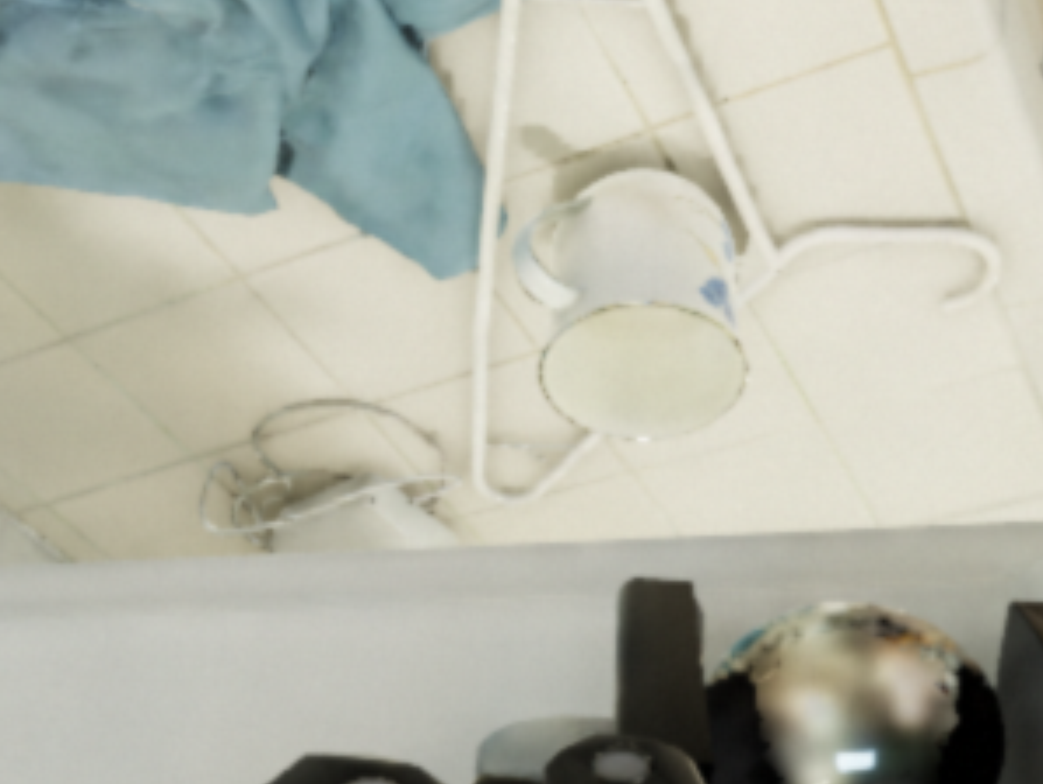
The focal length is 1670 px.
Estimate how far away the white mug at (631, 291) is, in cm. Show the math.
True size ~ 11.9 cm
Endpoints: (606, 175), (664, 437)
Size in the image = sqrt((664 - 606)**2 + (437 - 175)**2) = 268 px
Distance = focal length * true size / size in the image = 1670 * 11.9 / 268 = 74.2 cm
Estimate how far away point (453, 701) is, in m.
0.196
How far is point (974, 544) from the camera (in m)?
0.203
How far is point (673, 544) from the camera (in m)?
0.211
